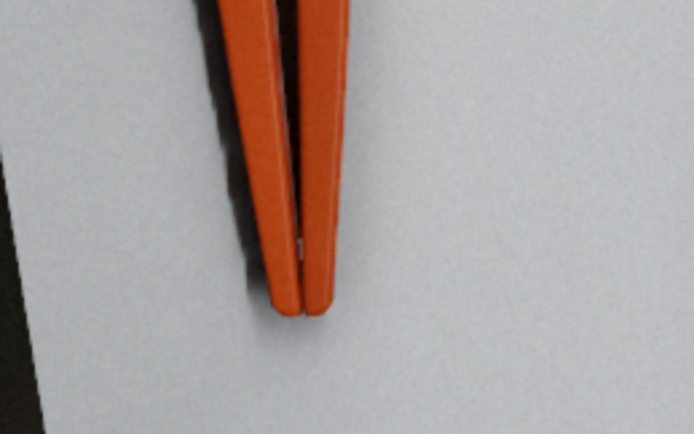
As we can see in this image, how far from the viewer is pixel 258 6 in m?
0.193

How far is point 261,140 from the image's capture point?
196 mm

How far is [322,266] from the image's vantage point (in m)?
0.199

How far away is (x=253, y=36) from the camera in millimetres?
194

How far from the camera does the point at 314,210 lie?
7.78 inches
